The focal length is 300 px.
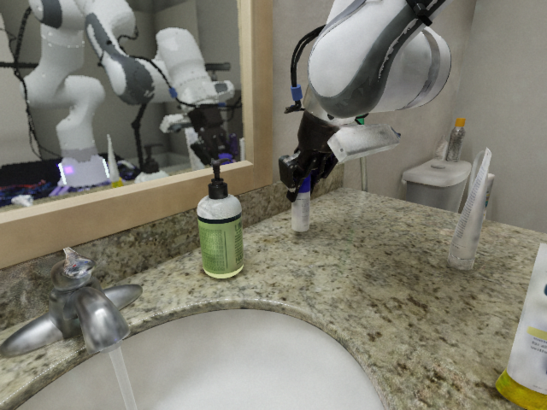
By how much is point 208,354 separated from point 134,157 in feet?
1.060

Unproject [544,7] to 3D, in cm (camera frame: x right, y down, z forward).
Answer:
(118.4, -86.6, 131.7)

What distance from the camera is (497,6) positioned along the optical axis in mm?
1419

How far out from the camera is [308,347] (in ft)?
1.380

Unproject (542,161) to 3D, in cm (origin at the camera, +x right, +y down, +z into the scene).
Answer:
(129.9, -21.3, 145.4)

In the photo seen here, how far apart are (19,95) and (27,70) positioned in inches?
1.19

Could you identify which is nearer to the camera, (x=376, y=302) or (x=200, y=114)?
(x=376, y=302)

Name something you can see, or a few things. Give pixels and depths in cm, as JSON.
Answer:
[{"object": "green soap bottle", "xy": [214, 243], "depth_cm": 44.6}, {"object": "lotion bottle", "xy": [301, 199], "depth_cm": 57.7}]

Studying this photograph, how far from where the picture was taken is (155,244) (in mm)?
503

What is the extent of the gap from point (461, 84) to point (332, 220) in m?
1.425

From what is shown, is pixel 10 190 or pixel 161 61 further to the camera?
pixel 161 61

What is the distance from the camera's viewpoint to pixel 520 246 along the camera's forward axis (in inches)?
22.44

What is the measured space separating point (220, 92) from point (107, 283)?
366 millimetres

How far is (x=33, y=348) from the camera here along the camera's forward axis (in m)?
0.349

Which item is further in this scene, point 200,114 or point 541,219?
point 541,219

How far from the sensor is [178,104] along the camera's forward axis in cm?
48.8

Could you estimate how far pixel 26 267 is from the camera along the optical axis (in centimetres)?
37.9

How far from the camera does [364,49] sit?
278 mm
